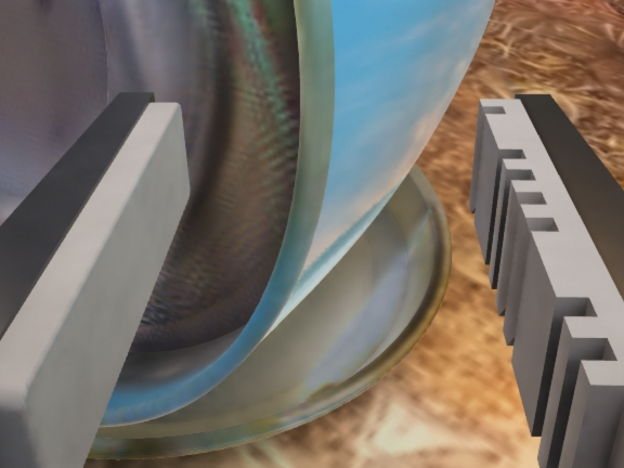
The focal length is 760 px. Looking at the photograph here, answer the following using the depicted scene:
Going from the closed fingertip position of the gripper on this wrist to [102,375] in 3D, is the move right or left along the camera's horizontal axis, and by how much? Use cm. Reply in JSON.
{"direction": "left", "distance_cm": 1.7}

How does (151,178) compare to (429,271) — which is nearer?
(151,178)

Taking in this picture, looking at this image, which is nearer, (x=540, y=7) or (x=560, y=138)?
(x=560, y=138)

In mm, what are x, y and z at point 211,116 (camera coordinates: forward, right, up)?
(116, -15, 18)

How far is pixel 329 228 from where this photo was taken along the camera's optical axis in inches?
4.14

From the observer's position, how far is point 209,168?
0.121 metres

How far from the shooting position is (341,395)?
0.159 meters

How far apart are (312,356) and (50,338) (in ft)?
0.475

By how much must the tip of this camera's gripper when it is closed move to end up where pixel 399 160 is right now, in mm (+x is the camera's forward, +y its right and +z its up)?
(43, 12, 3)

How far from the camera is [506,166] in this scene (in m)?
0.063

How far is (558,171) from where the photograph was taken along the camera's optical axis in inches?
2.46

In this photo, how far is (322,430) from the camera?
0.173 meters

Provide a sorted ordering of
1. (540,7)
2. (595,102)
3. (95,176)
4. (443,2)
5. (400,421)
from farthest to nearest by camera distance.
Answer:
1. (540,7)
2. (595,102)
3. (400,421)
4. (443,2)
5. (95,176)

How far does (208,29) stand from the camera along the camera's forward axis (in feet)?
0.358

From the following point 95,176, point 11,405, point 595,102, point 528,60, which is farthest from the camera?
point 528,60

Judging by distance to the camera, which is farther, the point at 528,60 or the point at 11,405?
the point at 528,60

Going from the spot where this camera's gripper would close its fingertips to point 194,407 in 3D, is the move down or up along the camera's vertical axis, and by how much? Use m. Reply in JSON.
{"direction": "down", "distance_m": 0.048}

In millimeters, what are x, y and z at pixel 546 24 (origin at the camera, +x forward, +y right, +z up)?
(368, 113, 101)

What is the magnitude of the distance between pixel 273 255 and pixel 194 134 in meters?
0.024

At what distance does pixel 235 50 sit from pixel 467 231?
142mm

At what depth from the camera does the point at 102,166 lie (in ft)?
0.212

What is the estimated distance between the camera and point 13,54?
0.127m

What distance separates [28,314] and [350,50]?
0.055 metres

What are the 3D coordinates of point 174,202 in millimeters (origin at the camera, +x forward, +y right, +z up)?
(76, -14, 3)

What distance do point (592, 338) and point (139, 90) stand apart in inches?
3.19

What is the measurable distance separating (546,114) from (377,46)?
0.098ft

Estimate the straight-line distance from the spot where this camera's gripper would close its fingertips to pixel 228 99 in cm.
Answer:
3.7
